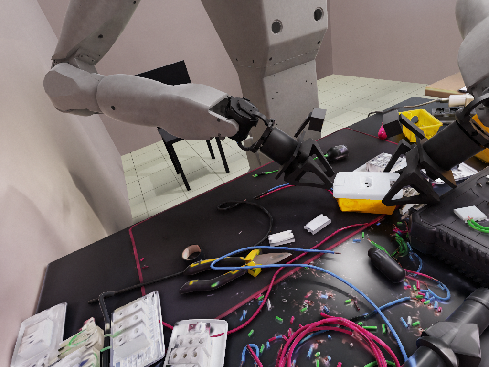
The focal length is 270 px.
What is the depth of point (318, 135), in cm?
88.0
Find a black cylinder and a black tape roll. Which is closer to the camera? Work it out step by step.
Black cylinder: pixel (385, 259), depth ≈ 39.7 cm
Black tape roll: pixel (185, 251), depth ≈ 51.8 cm
Comparison: 39.7 < 51.8
Closer to the camera: black cylinder
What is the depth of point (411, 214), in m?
0.42
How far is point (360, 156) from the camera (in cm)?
68.2
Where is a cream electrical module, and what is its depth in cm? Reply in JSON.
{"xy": [90, 339], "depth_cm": 40.1}
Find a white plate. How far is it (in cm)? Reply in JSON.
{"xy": [137, 325], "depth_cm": 38.5}
